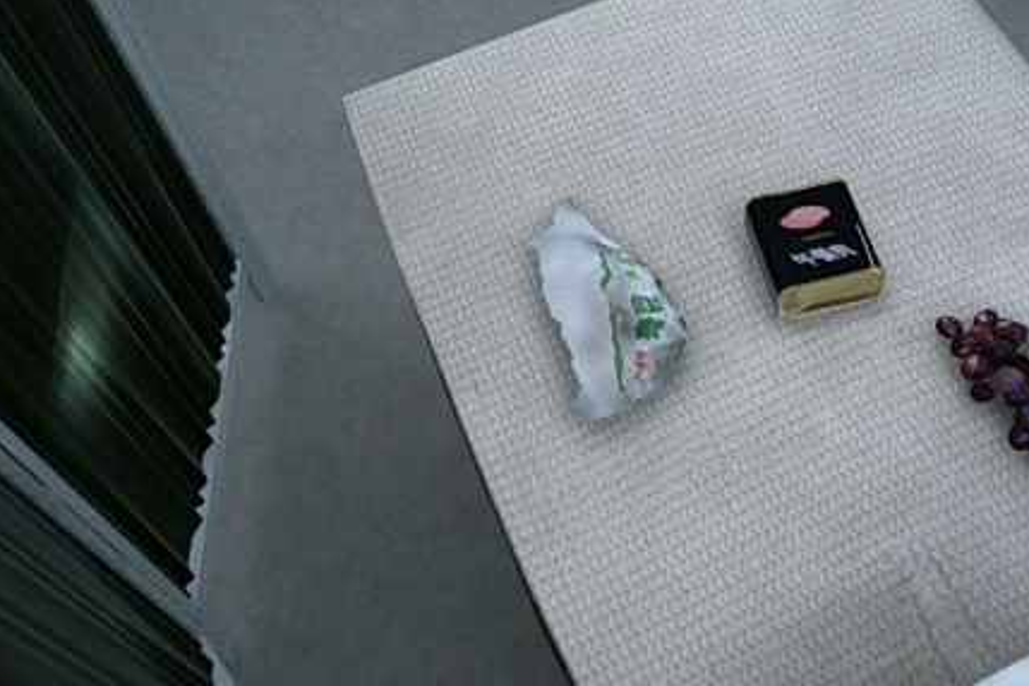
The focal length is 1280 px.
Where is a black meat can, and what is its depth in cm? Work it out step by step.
Pixel: (790, 236)
Opposite edges: (791, 187), (835, 309)
Span in pixels = √((835 − 791)² + (309 − 187)²) = 130 px
Actual span ≈ 10.7 cm
Distance = focal length × actual span ÷ span in pixels = 1280 × 10.7 ÷ 130 = 105.4 cm
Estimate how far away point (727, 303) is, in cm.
107.3
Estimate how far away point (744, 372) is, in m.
1.04
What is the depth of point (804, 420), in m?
1.01
